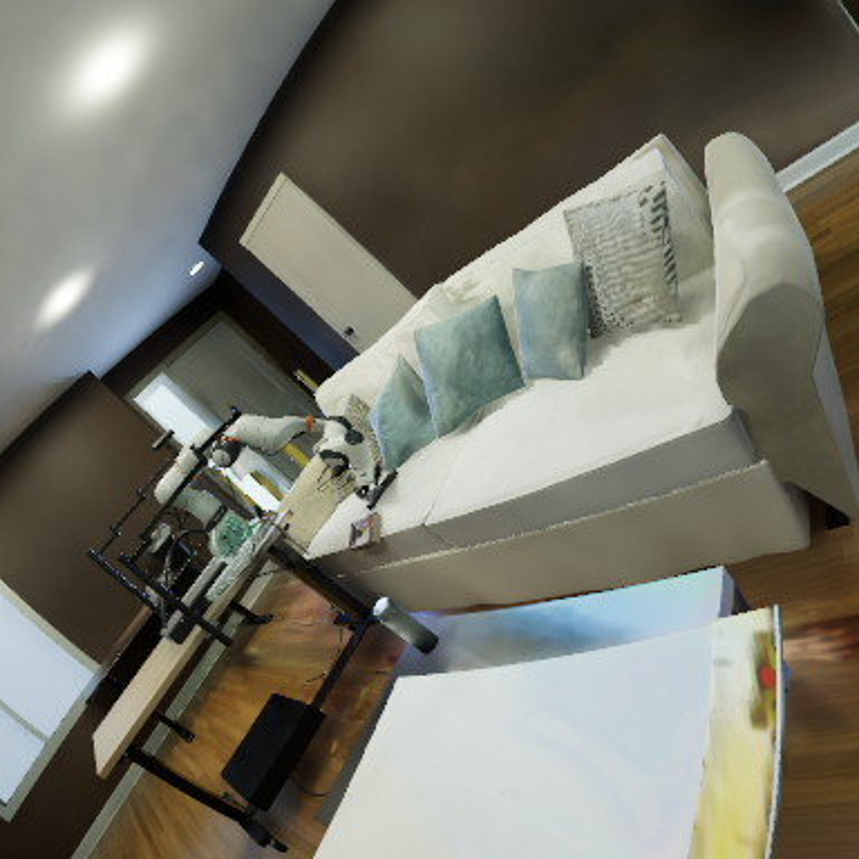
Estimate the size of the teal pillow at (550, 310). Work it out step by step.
Real size ≈ 32.4 cm
Opposite edges: (547, 268), (555, 380)
Size in pixels = √((555 - 547)² + (380 - 268)²) = 112 px
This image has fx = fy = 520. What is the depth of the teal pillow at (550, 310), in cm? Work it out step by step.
Distance from the camera = focal length × real size / size in pixels = 520 × 32.4 / 112 = 150.4 cm
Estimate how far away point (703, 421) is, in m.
0.862
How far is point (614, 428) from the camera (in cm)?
105.9
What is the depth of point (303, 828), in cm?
150.2
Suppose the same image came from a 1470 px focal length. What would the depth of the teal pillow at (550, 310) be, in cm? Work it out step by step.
Distance from the camera = focal length × real size / size in pixels = 1470 × 32.4 / 112 = 425.2 cm
